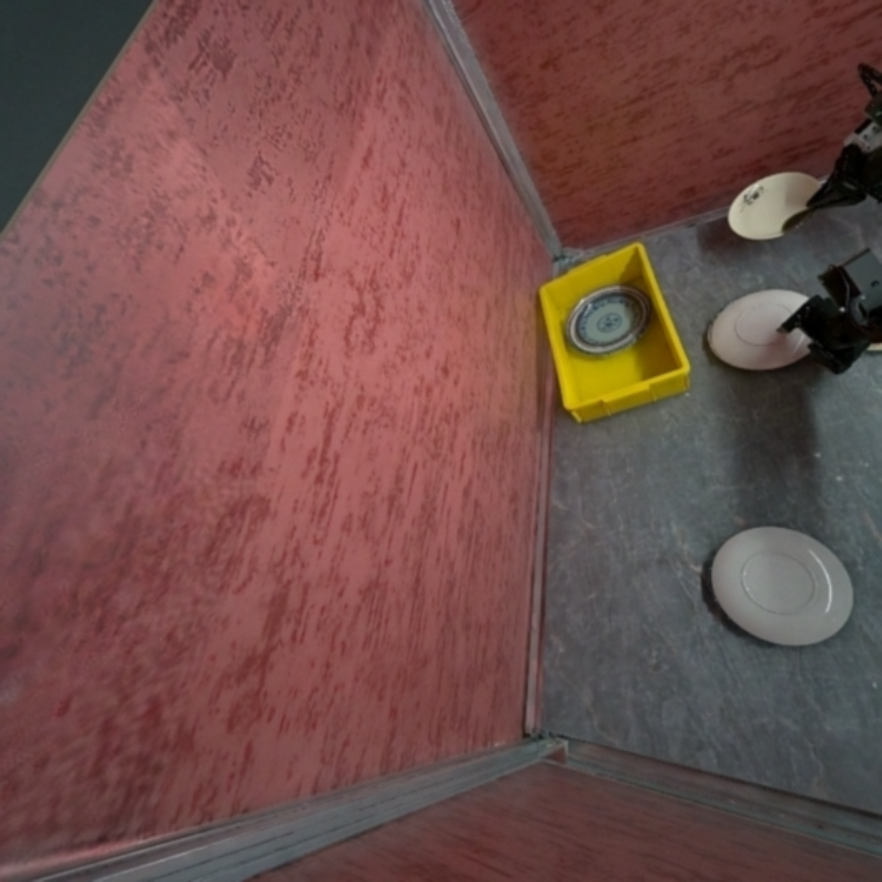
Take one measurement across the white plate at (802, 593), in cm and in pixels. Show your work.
Physical span ≈ 17.9 cm
Edges: (757, 636), (807, 535)
Span in pixels = √((807 − 757)² + (636 − 535)²) = 113 px
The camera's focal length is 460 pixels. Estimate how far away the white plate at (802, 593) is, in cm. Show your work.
Distance = focal length × physical span / span in pixels = 460 × 17.9 / 113 = 72.9 cm
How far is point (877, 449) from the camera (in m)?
0.750
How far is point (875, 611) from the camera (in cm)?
67.8
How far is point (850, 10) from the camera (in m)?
0.763
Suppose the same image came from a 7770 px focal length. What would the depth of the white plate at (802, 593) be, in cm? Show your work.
Distance = focal length × physical span / span in pixels = 7770 × 17.9 / 113 = 1230.8 cm
